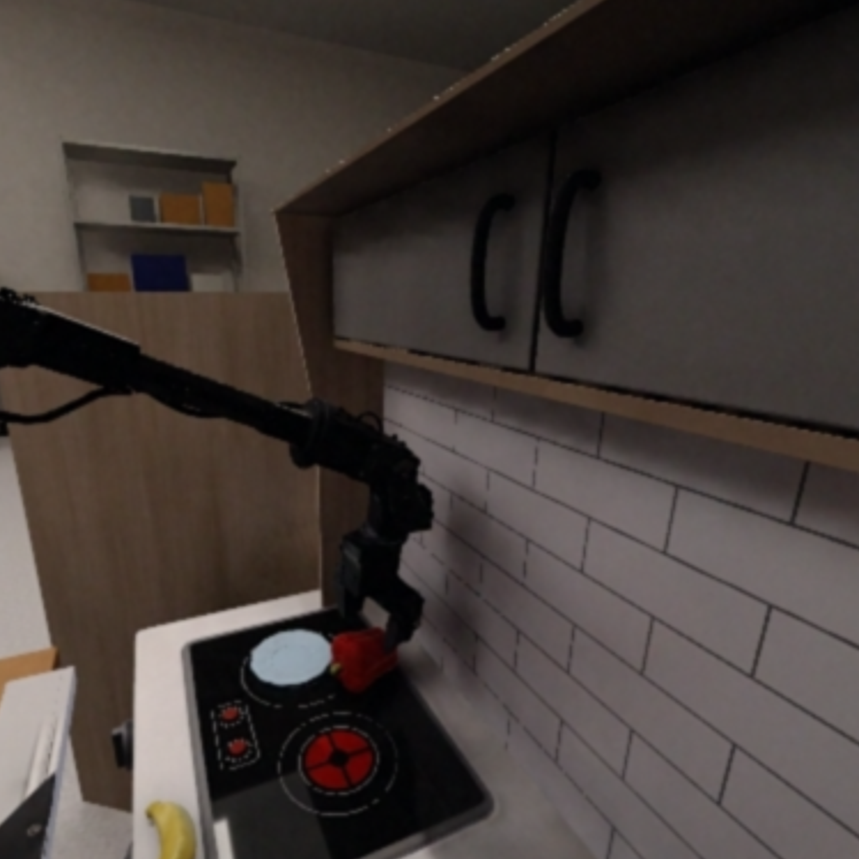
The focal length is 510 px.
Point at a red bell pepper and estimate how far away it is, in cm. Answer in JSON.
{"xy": [359, 664], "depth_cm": 44.3}
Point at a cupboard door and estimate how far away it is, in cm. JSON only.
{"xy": [449, 292], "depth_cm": 31.2}
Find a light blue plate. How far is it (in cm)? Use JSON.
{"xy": [302, 655], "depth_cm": 50.3}
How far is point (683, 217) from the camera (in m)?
0.175
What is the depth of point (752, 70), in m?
0.152
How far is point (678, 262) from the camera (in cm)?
17.8
